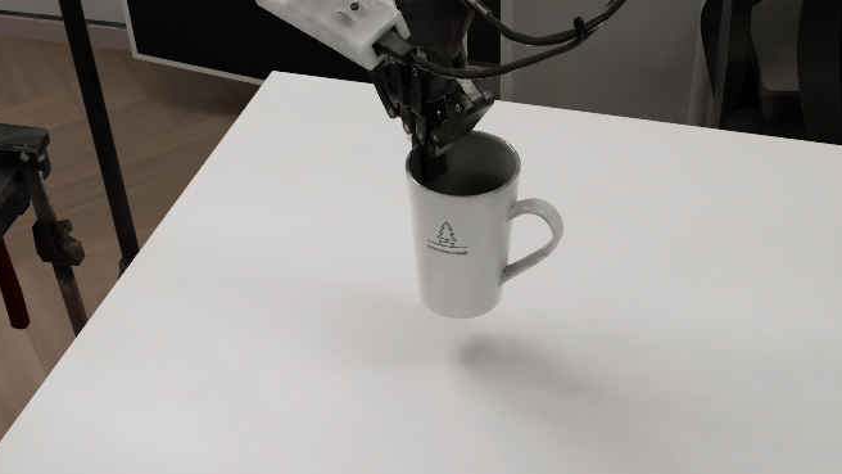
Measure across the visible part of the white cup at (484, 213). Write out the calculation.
Physical size ≈ 13.8 cm
Opposite edges: (477, 131), (494, 308)
Size in pixels = √((494 − 477)² + (308 − 131)²) = 178 px
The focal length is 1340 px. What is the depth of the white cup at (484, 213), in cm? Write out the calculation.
Distance from the camera = focal length × physical size ÷ size in pixels = 1340 × 13.8 ÷ 178 = 103.9 cm
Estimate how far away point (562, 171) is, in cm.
125.3
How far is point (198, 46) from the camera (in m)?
2.549
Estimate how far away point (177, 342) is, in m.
1.153
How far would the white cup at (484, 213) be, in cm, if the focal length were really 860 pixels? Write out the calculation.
Distance from the camera = focal length × physical size ÷ size in pixels = 860 × 13.8 ÷ 178 = 66.7 cm
